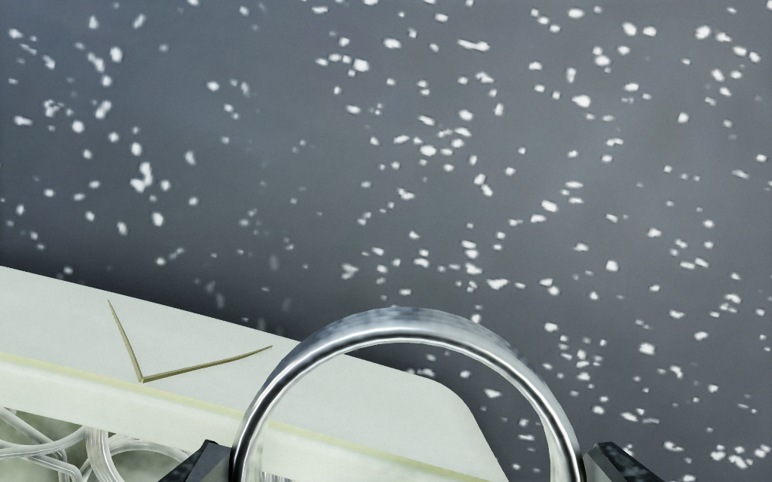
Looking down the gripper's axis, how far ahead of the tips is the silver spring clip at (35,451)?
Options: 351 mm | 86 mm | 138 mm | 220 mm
86 mm
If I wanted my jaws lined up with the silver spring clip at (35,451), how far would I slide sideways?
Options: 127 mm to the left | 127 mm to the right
127 mm to the left
